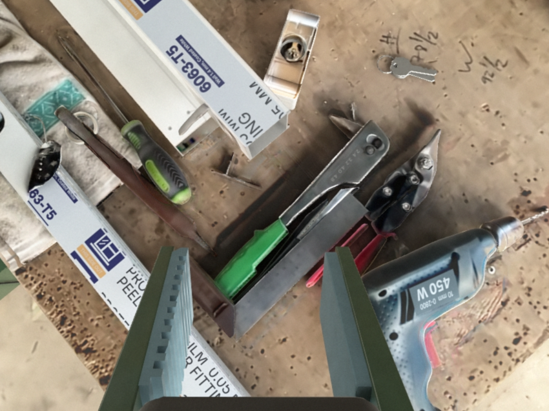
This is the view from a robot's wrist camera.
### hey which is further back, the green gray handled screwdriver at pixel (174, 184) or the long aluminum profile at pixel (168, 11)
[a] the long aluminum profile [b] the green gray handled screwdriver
[b] the green gray handled screwdriver

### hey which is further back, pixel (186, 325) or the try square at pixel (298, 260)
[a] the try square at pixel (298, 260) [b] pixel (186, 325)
[a] the try square at pixel (298, 260)

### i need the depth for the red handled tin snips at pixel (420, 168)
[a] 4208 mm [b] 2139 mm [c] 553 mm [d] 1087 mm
[c] 553 mm

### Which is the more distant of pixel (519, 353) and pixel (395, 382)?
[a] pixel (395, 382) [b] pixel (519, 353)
[b] pixel (519, 353)

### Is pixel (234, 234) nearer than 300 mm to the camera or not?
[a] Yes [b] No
[b] No

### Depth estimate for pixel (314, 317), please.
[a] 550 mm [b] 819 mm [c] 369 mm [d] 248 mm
[a] 550 mm

